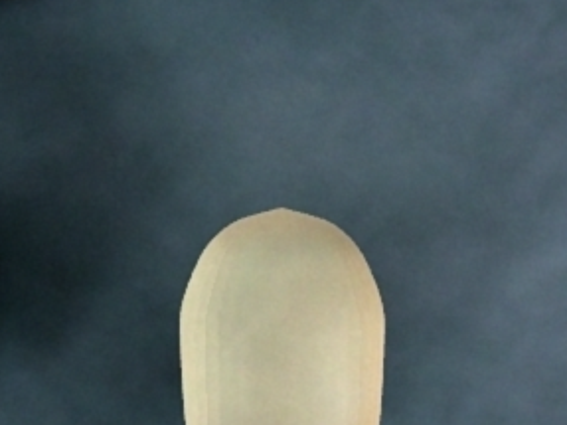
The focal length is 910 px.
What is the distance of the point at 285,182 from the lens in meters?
0.18

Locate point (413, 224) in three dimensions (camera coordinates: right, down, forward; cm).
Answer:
(2.5, 0.2, 17.6)

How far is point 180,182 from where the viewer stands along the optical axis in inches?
6.91

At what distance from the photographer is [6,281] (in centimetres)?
17.6

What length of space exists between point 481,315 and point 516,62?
0.05 m

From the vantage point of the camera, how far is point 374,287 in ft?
0.45

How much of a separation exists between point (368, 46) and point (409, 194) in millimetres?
29

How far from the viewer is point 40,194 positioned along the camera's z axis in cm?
17.5

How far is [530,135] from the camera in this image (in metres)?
0.18

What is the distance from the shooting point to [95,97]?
175 millimetres

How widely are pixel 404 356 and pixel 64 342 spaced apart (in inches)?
2.63

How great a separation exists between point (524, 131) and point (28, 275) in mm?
99

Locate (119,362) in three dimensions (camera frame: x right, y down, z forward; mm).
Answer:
(-32, 30, 176)

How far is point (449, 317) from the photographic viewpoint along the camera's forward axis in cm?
17.7
